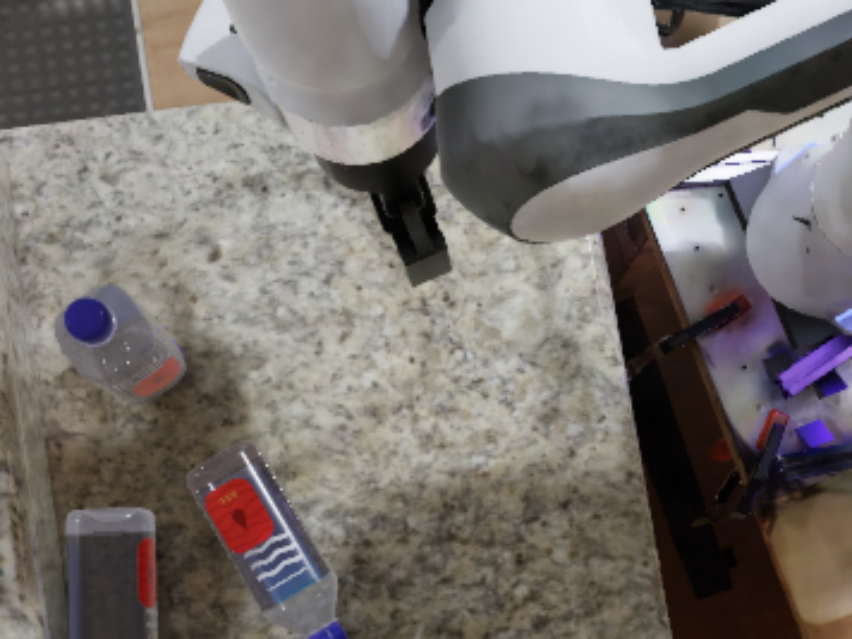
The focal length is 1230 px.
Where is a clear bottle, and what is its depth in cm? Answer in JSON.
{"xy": [159, 364], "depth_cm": 92.6}
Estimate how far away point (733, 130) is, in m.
0.486
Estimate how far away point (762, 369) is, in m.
1.166
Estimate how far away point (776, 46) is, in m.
0.461
